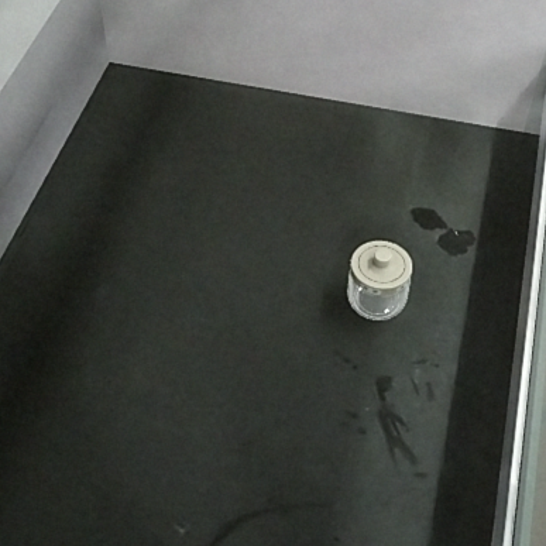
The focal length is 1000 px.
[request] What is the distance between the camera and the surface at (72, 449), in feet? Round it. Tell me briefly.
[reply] I'd estimate 4 feet.
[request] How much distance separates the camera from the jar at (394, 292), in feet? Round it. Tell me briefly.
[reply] Depth: 4 feet.
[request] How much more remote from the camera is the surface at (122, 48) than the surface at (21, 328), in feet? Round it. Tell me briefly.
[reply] My estimate is 1 foot.
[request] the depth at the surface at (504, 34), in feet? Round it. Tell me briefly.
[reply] It's about 5 feet away.
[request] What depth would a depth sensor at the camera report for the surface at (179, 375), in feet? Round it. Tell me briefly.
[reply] Its depth is about 4 feet.
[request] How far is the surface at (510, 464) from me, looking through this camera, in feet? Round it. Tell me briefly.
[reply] Around 3 feet.
